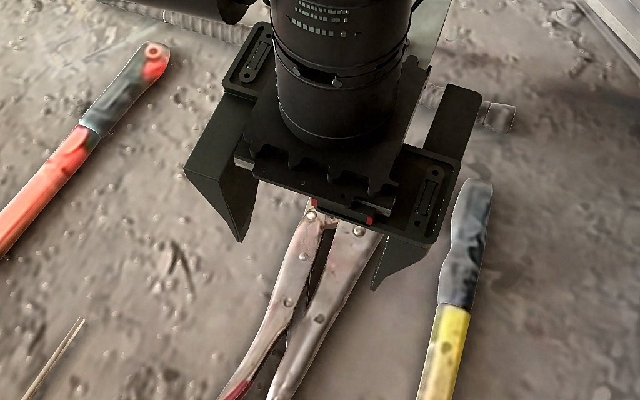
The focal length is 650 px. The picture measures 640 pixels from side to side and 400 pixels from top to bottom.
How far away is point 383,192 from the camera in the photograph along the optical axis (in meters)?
0.303

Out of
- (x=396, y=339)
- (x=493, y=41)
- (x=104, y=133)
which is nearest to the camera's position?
(x=396, y=339)

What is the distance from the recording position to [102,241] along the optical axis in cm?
45.8

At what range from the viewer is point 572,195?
47.6 cm

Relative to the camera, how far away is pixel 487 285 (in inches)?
17.45

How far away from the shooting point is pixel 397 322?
1.415 feet

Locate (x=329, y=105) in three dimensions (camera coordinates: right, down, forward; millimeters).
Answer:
(4, -40, 277)

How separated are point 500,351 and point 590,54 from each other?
272mm

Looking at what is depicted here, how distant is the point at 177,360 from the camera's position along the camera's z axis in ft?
1.372

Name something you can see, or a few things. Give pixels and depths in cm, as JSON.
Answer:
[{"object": "thin stick", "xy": [34, 390], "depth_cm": 40.0}, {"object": "hammer", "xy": [57, 172], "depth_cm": 46.6}, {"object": "silver locking pliers", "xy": [317, 317], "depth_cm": 41.5}]

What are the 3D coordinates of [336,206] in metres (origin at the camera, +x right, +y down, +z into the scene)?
(0.008, 0.003, 0.307)

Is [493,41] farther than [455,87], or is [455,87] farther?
[493,41]

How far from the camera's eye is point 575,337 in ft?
1.399

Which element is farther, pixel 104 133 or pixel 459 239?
pixel 104 133

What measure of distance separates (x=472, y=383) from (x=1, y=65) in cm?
43.9

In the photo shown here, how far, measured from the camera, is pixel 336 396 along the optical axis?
40.8cm

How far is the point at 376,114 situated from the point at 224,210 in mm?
111

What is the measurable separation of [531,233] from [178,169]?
0.262 meters
